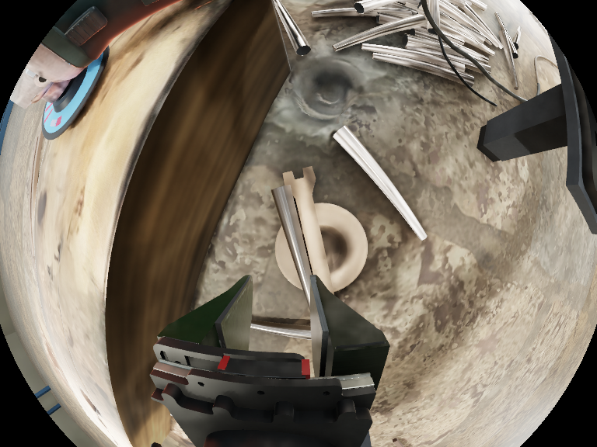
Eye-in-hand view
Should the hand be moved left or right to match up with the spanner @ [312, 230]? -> right
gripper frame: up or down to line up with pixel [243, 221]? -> up
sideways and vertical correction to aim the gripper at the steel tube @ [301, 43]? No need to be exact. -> 1 cm right, 26 cm up
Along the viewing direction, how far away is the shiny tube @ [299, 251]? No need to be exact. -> 22 cm
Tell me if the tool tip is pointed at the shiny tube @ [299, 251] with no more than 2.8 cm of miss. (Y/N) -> Y
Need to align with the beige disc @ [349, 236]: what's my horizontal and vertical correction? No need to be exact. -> 7 cm right, 2 cm up
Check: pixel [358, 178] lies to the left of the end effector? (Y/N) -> N
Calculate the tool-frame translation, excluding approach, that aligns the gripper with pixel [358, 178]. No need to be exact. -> 8 cm right, 9 cm up
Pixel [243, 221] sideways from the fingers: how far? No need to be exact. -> 5 cm left
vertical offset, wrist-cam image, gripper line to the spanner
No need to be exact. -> 3 cm up
